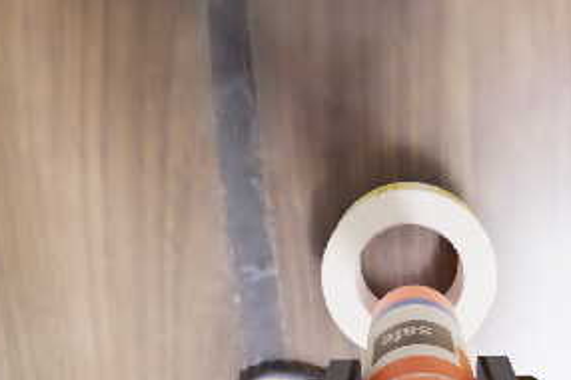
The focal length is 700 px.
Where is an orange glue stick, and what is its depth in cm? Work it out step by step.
Pixel: (430, 335)
Edges: (365, 352), (467, 349)
Size in pixels = √((467 − 365)² + (352 − 349)²) = 102 px
Physical size ≈ 2.4 cm
Distance from the camera = focal length × physical size ÷ size in pixels = 700 × 2.4 ÷ 102 = 16.5 cm
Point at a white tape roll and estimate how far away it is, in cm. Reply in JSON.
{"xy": [446, 213], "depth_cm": 24.2}
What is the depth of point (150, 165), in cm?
27.3
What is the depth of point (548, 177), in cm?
26.3
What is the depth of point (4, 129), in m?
0.273
